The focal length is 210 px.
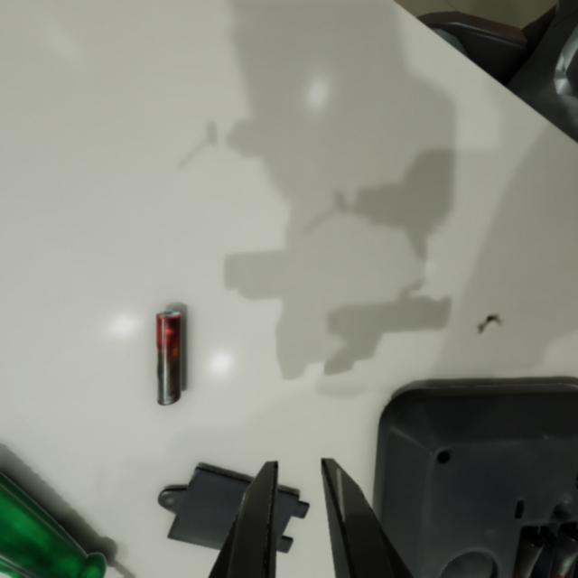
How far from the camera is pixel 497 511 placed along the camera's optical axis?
0.355ft

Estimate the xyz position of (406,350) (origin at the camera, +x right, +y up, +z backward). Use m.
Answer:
(0.065, -0.034, -0.117)

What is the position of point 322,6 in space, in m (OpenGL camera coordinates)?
(0.015, 0.125, -0.093)

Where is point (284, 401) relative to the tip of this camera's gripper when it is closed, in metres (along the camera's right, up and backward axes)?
(-0.007, 0.007, -0.034)

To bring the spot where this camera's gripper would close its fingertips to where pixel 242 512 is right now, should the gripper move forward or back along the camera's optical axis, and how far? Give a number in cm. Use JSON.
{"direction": "back", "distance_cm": 2.7}

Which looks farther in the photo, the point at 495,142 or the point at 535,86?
the point at 535,86

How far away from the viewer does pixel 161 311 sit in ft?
0.339

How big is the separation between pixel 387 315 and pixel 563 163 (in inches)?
4.79

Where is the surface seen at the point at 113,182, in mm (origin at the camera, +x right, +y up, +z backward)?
(-79, 48, -95)

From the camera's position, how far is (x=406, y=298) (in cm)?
11.3

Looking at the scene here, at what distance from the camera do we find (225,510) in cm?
11.6

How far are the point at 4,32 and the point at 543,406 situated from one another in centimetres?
30.1

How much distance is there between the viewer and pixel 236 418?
113 mm

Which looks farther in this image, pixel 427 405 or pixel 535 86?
pixel 535 86

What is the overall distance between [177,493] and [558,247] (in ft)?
0.810

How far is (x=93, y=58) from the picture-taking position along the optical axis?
0.089 meters

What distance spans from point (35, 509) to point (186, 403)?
0.089 m

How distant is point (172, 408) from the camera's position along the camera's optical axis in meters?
0.110

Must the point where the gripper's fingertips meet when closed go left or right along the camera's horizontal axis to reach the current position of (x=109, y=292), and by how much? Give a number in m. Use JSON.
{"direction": "left", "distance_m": 0.090}

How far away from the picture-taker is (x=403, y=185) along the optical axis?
106 mm

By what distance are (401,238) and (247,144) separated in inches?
3.46

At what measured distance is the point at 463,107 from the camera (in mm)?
104

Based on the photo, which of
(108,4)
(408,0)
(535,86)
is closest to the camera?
(108,4)

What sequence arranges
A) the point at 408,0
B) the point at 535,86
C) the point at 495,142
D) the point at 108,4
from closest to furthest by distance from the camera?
the point at 108,4
the point at 495,142
the point at 535,86
the point at 408,0

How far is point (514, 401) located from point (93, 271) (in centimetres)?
22.2

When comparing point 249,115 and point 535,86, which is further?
point 535,86

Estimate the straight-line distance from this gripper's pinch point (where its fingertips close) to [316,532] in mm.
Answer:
91
